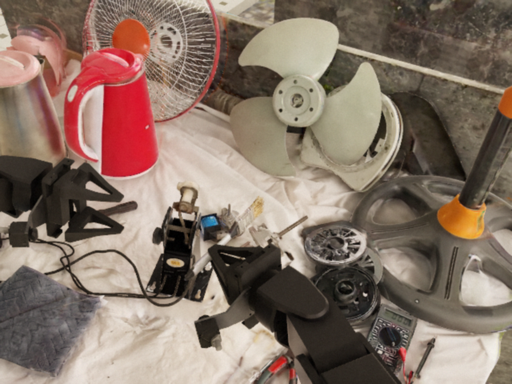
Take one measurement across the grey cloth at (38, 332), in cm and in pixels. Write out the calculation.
True span: about 16.1 cm
Edges: (25, 367), (57, 282)
Apparent span = sqrt((57 - 25)^2 + (367 - 282)^2) = 91 px
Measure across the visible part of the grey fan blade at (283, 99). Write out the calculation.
True span: about 35.3 cm
Edges: (231, 111), (377, 79)
Apparent span = sqrt((377 - 231)^2 + (111 - 79)^2) = 149 px
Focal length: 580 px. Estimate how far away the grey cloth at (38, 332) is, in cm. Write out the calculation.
Distance = focal length * true span / apparent span = 580 * 16.1 / 91 = 102.6 cm
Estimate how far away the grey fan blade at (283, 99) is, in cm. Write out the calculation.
Distance = focal length * true span / apparent span = 580 * 35.3 / 149 = 137.4 cm
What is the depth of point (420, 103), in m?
1.262
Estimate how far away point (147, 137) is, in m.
1.262
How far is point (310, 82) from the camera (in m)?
1.256
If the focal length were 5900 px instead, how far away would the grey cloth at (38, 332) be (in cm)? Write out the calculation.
Distance = focal length * true span / apparent span = 5900 * 16.1 / 91 = 1043.8 cm
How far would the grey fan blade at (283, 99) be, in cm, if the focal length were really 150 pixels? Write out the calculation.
Distance = focal length * true span / apparent span = 150 * 35.3 / 149 = 35.5 cm
